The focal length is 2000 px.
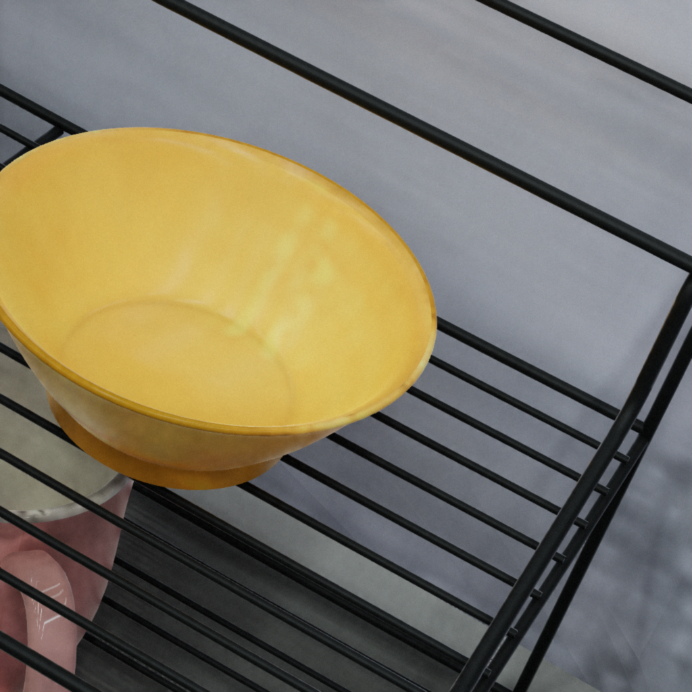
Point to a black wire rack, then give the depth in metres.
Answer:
(680, 308), 0.473 metres

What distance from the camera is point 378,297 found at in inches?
21.52

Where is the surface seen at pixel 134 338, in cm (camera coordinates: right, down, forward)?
(-5.8, -0.2, 55.0)

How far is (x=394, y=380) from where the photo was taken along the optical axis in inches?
19.95

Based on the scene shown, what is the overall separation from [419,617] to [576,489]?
0.754ft

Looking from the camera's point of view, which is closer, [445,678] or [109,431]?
[109,431]

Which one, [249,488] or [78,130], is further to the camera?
[78,130]

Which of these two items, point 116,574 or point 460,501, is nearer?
point 116,574

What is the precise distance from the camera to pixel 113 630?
2.172 ft

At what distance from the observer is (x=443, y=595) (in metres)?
0.520

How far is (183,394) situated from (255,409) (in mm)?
20

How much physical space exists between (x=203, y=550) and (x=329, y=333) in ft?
0.554

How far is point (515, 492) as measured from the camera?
56.1 centimetres

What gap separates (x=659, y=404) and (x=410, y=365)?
108mm

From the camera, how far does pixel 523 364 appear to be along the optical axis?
0.604m

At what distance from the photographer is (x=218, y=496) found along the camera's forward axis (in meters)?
0.719

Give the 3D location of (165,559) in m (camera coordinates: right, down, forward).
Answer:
(-0.062, 0.074, 0.691)

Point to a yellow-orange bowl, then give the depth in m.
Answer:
(184, 312), 0.564 m

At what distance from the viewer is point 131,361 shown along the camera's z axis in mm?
542
